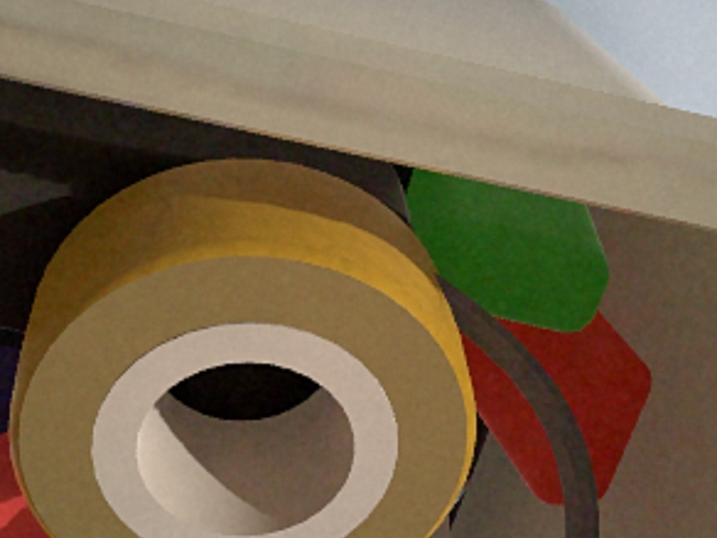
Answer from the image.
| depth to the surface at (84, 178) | 127 mm |
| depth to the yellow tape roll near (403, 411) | 122 mm |
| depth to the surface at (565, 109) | 96 mm |
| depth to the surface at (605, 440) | 149 mm |
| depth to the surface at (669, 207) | 99 mm |
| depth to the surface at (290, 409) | 143 mm |
